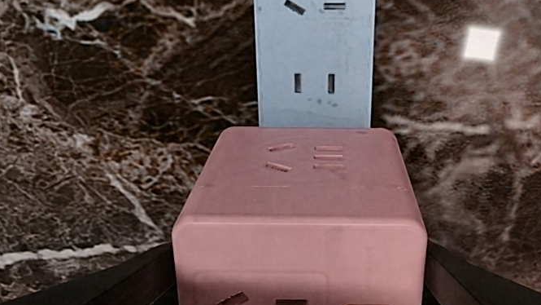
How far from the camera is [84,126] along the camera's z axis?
24.3cm

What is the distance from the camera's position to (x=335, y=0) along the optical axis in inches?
7.14

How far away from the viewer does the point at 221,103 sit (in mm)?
232

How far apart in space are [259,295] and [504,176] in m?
0.153

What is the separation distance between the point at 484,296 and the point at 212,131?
0.163 meters

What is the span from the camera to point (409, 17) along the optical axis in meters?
0.208

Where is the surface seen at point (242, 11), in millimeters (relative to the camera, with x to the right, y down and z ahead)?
(-12, -58, 214)

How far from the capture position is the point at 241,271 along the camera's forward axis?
127 mm

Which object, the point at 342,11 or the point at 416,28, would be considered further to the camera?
the point at 416,28

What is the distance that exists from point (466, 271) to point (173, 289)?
0.078 meters

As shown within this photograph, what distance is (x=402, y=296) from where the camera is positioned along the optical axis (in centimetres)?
12.6

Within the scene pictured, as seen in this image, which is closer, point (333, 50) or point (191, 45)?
point (333, 50)

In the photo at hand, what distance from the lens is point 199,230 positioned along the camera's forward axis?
123 mm

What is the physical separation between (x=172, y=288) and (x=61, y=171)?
13.1cm

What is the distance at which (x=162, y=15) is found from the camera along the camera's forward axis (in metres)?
0.219

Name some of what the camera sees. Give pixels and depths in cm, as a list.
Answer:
- blue power strip [324,15]: 18.4 cm

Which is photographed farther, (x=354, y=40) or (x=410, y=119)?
(x=410, y=119)

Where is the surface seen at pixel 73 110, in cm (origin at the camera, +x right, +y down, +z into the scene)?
(-8.6, -1.9, 24.0)
